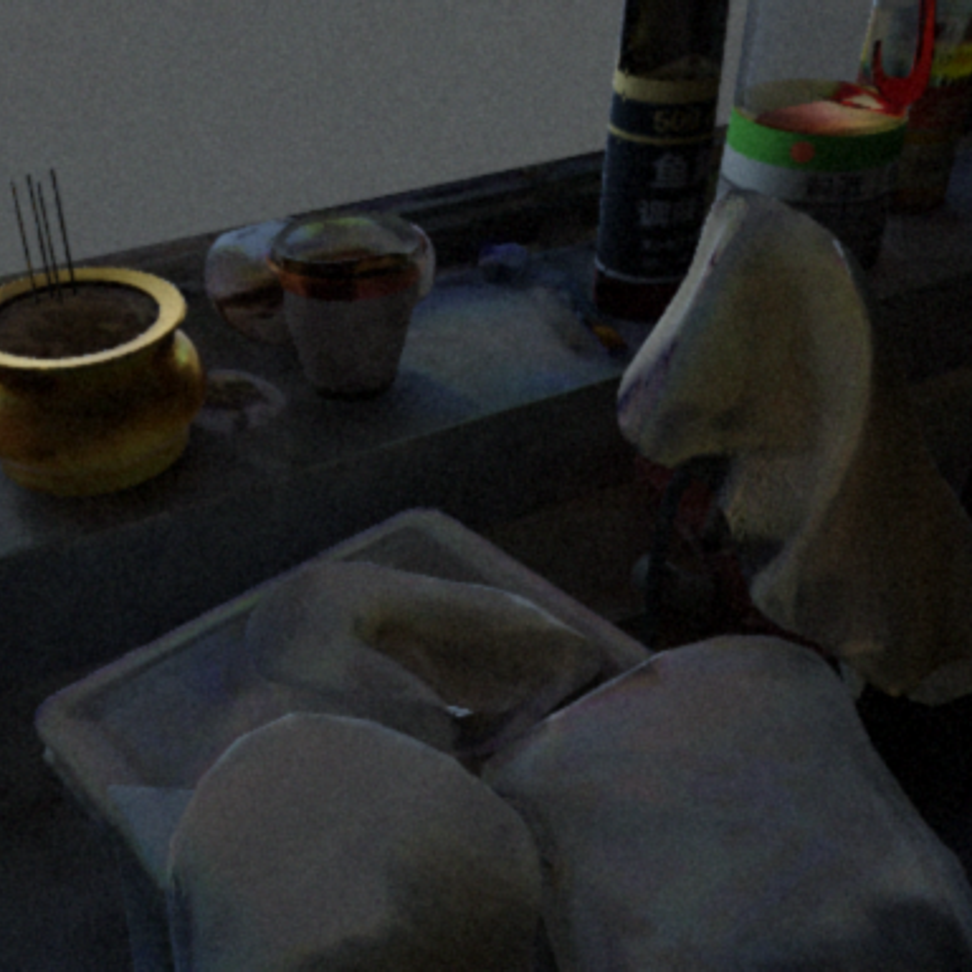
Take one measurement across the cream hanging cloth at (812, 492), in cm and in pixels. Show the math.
Actual size: about 18.5 cm
Opposite edges: (694, 255), (917, 701)
Apparent size = sqrt((917 - 694)^2 + (701 - 255)^2) = 499 px
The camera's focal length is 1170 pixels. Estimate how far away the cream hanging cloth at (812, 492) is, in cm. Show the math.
Distance from the camera = focal length * actual size / apparent size = 1170 * 18.5 / 499 = 43.4 cm
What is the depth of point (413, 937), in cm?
30.7
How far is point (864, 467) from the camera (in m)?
0.390
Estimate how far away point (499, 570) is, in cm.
51.2
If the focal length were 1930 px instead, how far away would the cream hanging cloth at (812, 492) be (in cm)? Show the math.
Distance from the camera = focal length * actual size / apparent size = 1930 * 18.5 / 499 = 71.6 cm
